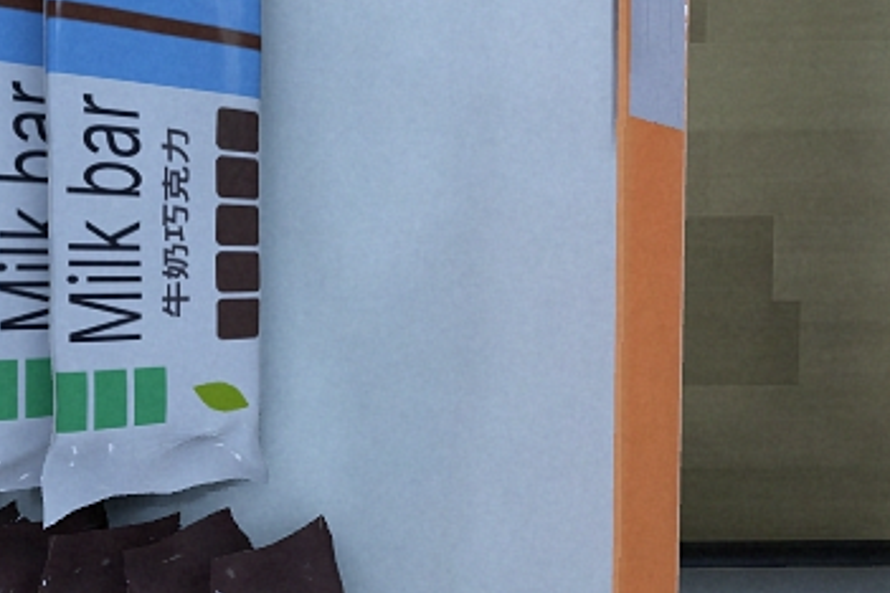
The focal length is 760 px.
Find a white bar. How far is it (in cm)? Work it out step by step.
Pixel: (171, 24)
Edges: (48, 184), (260, 179)
Span in the image = √((260 - 48)² + (184 - 179)²) = 212 px
Actual span ≈ 5.0 cm
Distance = focal length × actual span / span in the image = 760 × 5.0 / 212 = 17.9 cm
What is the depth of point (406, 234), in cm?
20.5
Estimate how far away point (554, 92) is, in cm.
20.2
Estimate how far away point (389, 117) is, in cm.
20.3
